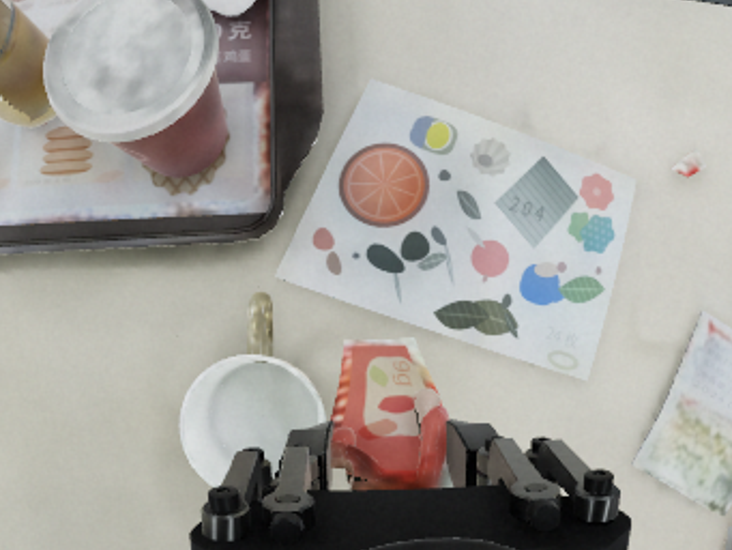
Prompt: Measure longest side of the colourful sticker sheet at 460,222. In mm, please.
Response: 210 millimeters.

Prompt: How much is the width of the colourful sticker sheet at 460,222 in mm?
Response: 147 millimeters.

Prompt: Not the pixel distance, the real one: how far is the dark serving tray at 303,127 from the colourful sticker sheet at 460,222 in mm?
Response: 118 millimeters.

